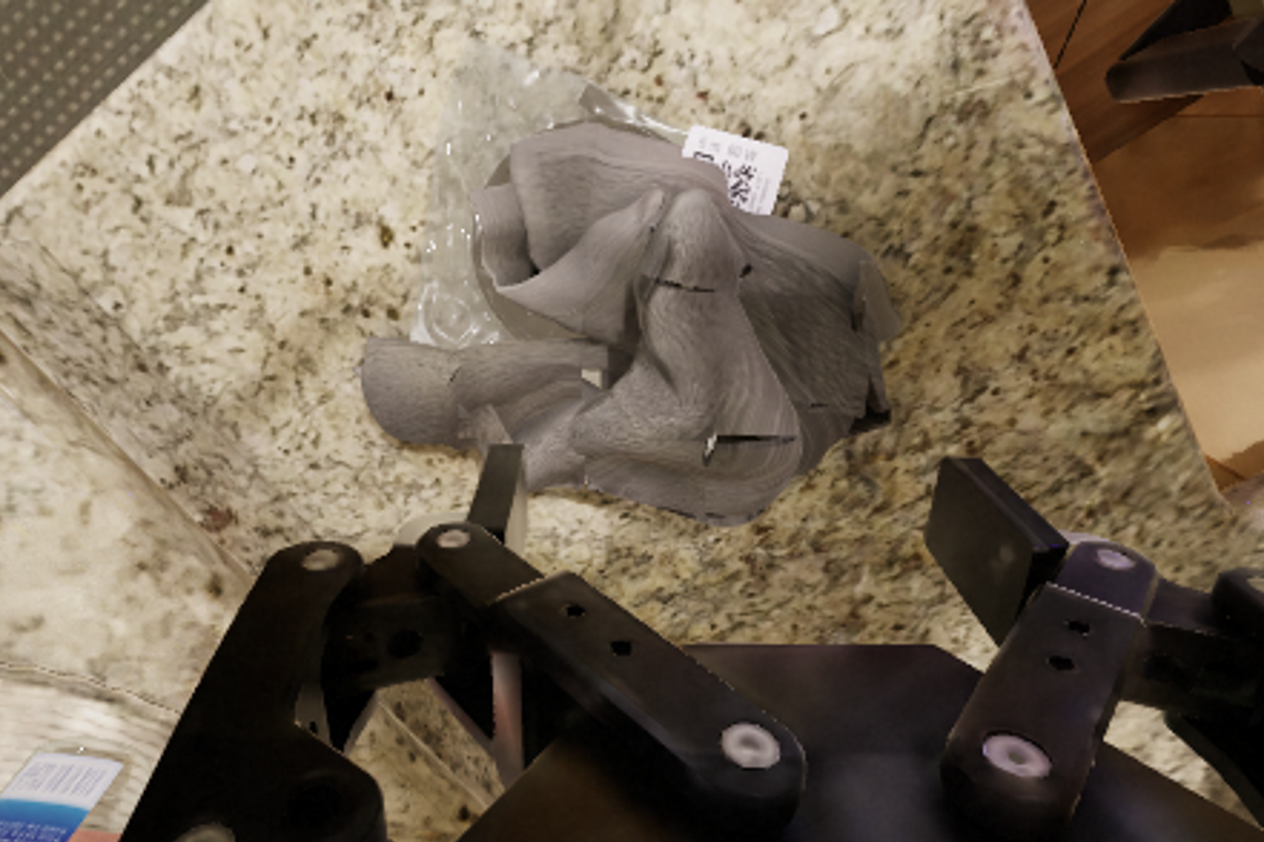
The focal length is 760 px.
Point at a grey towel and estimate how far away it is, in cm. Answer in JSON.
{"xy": [677, 365], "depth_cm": 31.6}
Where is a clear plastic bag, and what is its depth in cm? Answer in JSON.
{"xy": [471, 305], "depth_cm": 40.0}
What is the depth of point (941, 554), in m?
0.154
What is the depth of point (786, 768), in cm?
7.0
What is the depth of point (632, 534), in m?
0.476
